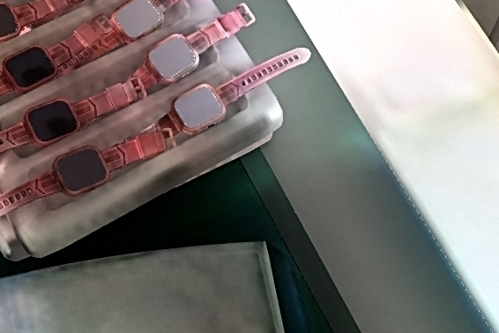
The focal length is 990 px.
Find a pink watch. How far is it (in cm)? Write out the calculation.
Location: (134, 17)
Opposite edges: (123, 4), (142, 37)
Apparent span = sqrt((142 - 123)^2 + (37 - 4)^2) = 38 px
Real span ≈ 4.3 cm
Depth = focal length * real span / apparent span = 990 * 4.3 / 38 = 112.0 cm
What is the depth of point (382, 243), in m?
1.077
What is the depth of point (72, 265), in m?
0.990
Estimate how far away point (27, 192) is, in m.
0.965
